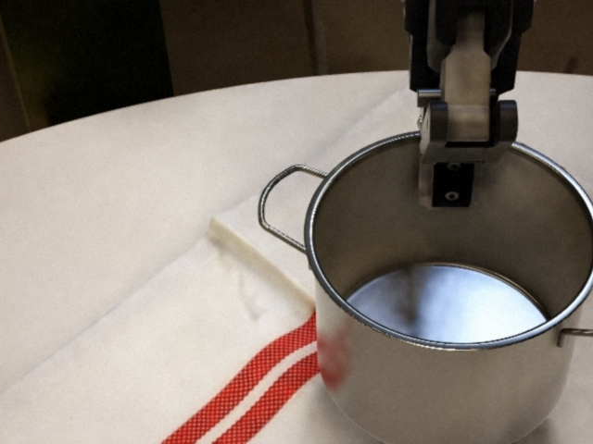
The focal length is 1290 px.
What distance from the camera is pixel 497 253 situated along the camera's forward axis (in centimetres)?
48.1

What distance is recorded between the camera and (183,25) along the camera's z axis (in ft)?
5.978

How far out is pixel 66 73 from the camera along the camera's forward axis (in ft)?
2.466

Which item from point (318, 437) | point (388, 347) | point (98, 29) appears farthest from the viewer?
point (98, 29)

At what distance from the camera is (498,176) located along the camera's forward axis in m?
0.452

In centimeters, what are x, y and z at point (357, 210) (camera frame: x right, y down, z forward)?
(2.2, -0.4, 45.6)

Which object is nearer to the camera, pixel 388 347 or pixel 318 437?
pixel 388 347

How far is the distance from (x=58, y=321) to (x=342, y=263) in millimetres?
128

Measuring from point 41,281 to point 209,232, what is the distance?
0.240ft

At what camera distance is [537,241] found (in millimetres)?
460

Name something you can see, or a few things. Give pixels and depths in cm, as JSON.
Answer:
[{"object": "steel pot", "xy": [471, 335], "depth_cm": 46.9}]

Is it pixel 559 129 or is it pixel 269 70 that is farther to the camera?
pixel 269 70

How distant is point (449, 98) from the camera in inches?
14.15

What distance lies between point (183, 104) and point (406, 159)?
0.610ft

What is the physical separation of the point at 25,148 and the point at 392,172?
0.695 feet

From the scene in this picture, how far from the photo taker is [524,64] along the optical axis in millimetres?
1734

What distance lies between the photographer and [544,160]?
1.426 ft

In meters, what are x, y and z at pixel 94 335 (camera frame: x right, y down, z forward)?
(-0.081, 0.045, 0.513)
